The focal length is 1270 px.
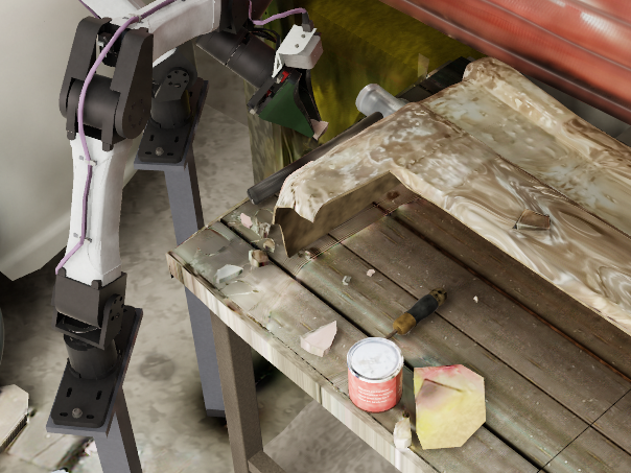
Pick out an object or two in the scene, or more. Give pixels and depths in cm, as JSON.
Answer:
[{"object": "flat yellow slab", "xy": [442, 389], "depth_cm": 164.2}, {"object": "screwdriver", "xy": [429, 306], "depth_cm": 172.2}]

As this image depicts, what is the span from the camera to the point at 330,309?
1.755 meters

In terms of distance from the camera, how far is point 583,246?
1.522 meters

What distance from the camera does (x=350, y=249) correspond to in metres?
1.834

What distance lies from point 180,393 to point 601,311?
1316 mm

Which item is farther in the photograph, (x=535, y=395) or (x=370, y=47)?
(x=370, y=47)

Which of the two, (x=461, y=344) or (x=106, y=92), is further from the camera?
(x=461, y=344)

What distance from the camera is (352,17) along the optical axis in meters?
2.384

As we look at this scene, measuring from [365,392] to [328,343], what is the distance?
0.392 ft

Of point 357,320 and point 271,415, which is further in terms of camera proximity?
point 271,415

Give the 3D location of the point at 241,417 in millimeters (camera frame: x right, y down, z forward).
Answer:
(-116, 285, 2006)

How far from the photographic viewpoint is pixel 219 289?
178.9 centimetres

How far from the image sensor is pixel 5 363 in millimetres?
2701

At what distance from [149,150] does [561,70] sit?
63.0cm

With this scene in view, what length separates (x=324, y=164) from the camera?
164.8 centimetres

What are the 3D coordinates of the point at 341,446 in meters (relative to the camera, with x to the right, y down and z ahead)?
(0.047, 0.387, 2.358)

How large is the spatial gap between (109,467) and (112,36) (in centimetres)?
66.1

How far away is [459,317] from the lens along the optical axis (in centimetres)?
173.6
